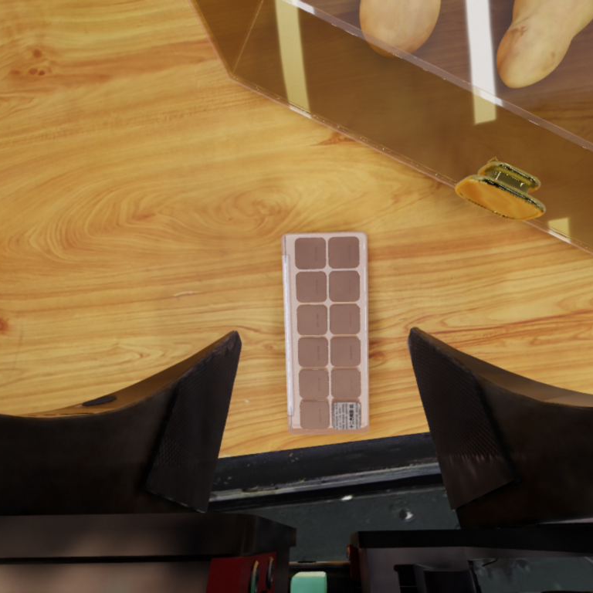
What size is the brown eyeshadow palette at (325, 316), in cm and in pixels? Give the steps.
Real size: about 12.8 cm
Edge pixels: (324, 232), (327, 433)
Size in pixels = sqrt((327 - 324)^2 + (433 - 232)^2) = 201 px
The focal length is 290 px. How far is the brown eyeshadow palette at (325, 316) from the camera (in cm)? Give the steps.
Depth = focal length * real size / size in pixels = 290 * 12.8 / 201 = 18.5 cm
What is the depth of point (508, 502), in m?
0.075
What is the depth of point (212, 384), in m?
0.114
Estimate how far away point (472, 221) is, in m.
0.188
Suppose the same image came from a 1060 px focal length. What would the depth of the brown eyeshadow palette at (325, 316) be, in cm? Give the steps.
Depth = focal length * real size / size in pixels = 1060 * 12.8 / 201 = 67.5 cm
